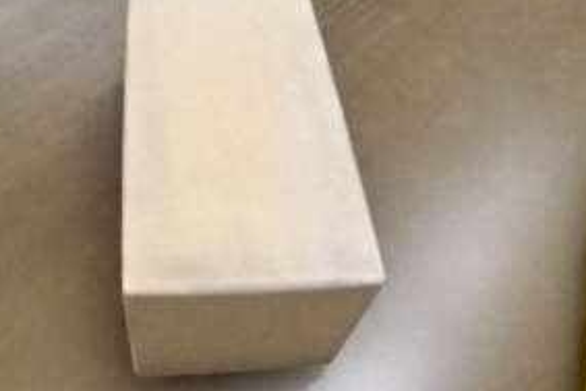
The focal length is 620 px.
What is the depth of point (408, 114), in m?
0.123
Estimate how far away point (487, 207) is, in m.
0.108
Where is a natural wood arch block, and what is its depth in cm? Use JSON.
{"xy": [239, 162], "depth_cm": 7.5}
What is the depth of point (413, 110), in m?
0.123
